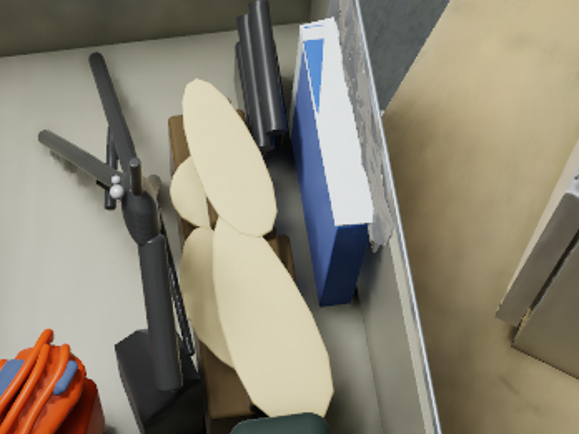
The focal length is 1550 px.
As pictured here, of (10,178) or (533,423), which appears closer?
(10,178)

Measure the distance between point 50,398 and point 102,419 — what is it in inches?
4.51

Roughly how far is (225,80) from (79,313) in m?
0.22

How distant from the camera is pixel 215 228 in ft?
3.37

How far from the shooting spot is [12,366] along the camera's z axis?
97.4 centimetres

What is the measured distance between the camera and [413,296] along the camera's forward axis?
88.6 centimetres

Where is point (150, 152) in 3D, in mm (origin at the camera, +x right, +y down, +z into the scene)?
(-106, -49, 1181)

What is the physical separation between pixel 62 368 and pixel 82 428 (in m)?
0.06

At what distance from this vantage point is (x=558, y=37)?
1.39m

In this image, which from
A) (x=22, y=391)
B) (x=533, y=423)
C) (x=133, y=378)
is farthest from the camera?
(x=533, y=423)

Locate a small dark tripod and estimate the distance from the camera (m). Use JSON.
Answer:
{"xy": [145, 235], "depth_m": 0.923}

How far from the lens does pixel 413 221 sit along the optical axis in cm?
132.0

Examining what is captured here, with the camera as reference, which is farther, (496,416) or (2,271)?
(496,416)

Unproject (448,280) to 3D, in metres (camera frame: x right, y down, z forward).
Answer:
(0.133, 0.053, 1.303)

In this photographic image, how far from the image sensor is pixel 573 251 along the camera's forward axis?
106.9 centimetres

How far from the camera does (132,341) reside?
102.4cm

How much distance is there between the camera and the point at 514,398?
1269 mm

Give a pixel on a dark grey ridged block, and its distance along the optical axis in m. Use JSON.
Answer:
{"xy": [262, 69], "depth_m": 1.091}

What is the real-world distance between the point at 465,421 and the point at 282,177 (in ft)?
0.84
